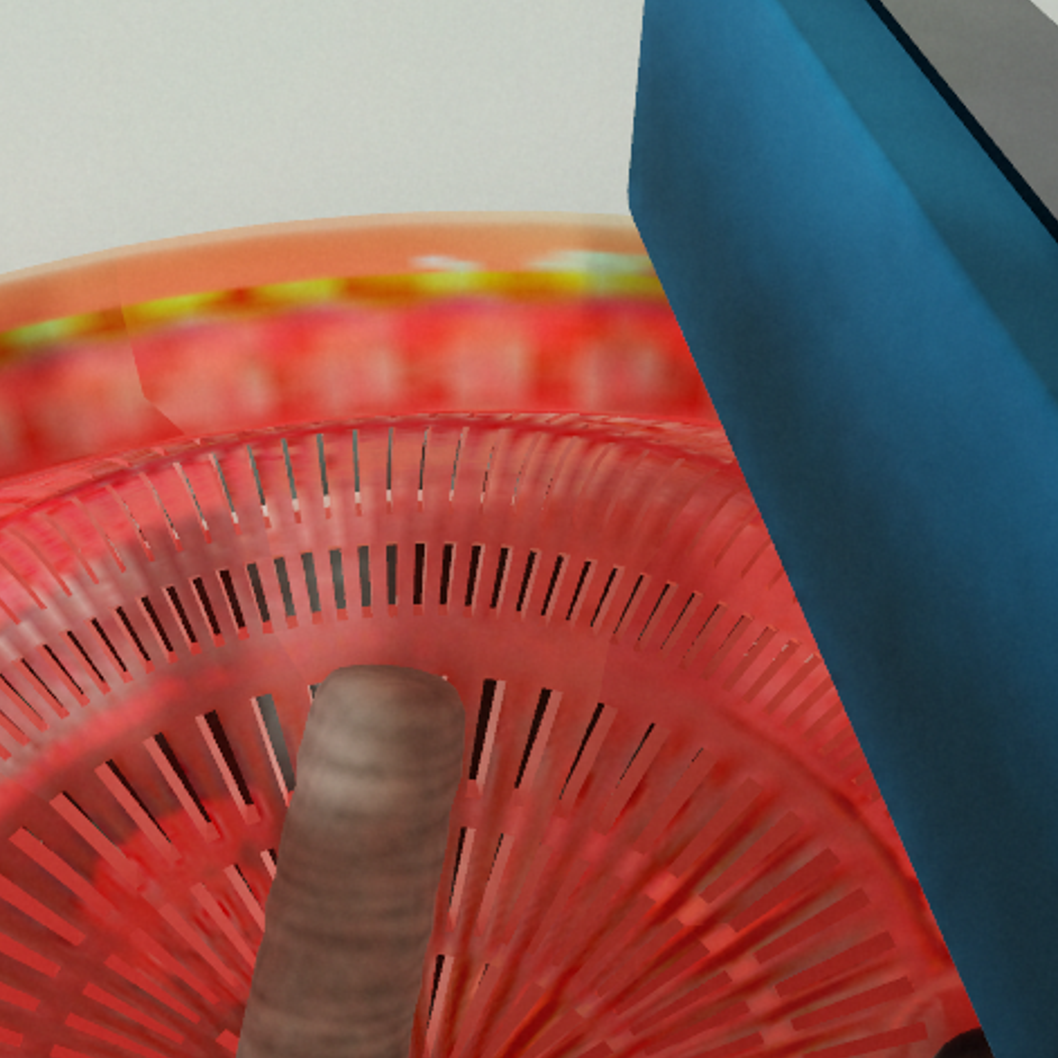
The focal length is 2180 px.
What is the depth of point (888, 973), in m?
0.235
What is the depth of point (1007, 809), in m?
0.050
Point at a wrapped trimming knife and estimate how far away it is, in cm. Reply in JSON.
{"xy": [335, 836], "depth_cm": 21.6}
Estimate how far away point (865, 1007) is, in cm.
23.6
